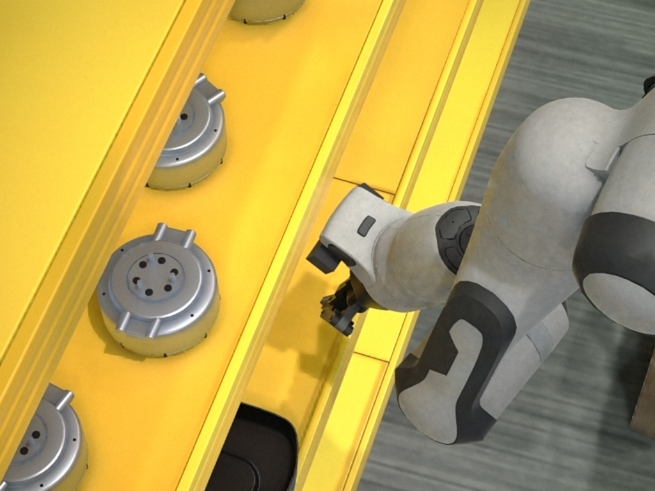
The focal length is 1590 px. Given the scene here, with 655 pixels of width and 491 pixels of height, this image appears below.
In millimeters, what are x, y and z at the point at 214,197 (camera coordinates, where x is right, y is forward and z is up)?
(-95, 1336, 41)

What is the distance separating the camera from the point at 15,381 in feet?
2.556

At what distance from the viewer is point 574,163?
43.51 inches

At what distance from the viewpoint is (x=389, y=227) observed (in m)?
1.476

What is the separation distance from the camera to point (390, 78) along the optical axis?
1.917 m

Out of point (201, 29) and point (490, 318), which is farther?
point (490, 318)

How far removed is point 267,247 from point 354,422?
85.5 cm

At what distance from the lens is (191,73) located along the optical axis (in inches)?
36.24

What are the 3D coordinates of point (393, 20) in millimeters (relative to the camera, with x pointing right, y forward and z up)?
(61, 1476, 209)

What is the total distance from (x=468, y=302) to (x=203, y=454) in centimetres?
23.8

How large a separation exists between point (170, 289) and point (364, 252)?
0.973 feet

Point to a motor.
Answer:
(172, 286)

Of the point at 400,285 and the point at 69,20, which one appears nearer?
the point at 69,20

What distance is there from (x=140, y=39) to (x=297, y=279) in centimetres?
89.7

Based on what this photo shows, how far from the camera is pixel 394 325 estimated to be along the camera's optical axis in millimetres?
2204

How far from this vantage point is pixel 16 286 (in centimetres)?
80.2

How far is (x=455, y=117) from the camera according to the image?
2.393 metres

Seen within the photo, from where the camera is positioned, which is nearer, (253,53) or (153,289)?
(153,289)
